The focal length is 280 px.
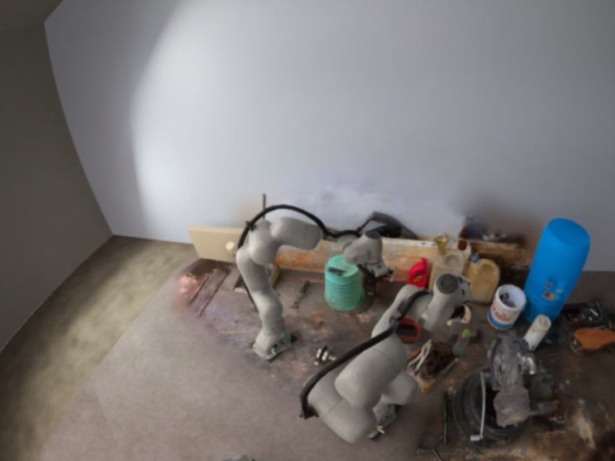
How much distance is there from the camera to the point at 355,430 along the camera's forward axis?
536 millimetres

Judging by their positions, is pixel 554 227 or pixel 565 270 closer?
pixel 565 270

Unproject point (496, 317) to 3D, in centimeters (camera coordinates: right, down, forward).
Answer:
(102.5, 46.7, 124.0)

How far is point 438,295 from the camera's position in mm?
737

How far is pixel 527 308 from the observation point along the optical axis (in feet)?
4.118

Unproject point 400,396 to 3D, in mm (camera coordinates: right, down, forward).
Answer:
(306, 541, 779)

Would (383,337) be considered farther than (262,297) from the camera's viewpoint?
No

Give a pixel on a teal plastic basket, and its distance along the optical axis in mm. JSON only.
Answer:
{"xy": [335, 290], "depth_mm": 1527}

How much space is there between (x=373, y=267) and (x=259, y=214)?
0.541 meters

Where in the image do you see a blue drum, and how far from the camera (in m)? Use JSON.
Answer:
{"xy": [559, 266], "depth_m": 0.989}

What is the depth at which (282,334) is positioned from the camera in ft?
4.520

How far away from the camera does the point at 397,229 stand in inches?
62.72

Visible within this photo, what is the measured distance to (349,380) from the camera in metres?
0.580

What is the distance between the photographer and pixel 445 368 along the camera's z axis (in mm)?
1144

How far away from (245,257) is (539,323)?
4.725ft

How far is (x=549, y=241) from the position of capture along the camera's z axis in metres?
1.036

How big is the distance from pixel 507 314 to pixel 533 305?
0.770 feet

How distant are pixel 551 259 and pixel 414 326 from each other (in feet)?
2.672

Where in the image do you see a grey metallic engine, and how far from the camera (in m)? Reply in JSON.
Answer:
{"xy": [510, 367], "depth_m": 0.737}

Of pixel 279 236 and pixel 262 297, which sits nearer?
pixel 279 236
